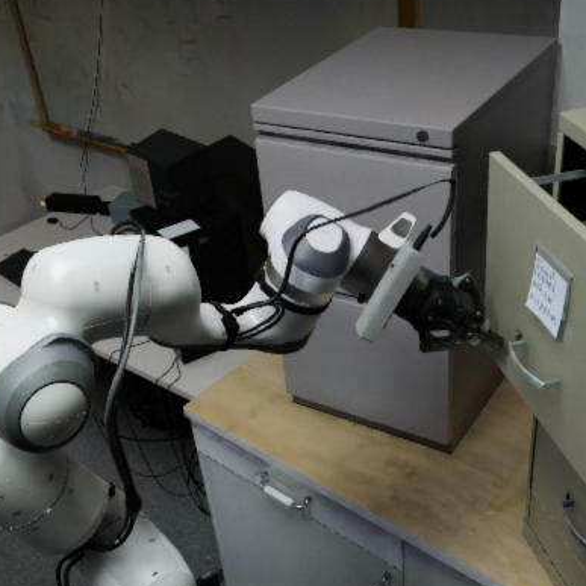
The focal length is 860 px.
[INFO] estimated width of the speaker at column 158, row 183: 0.21 meters
